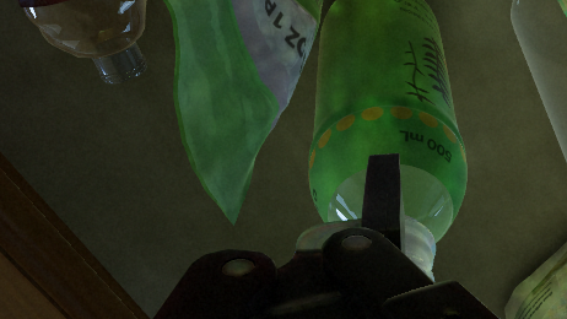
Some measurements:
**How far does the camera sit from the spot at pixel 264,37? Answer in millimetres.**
About 237 mm.

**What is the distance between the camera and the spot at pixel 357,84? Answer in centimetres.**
About 30.4 cm.

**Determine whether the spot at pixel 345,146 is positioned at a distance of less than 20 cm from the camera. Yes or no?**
No.

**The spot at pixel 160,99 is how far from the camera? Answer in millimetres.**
About 455 mm.

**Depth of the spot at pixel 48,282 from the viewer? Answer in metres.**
About 0.332 m.

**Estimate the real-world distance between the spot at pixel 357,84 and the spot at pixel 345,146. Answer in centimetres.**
About 3.8 cm.

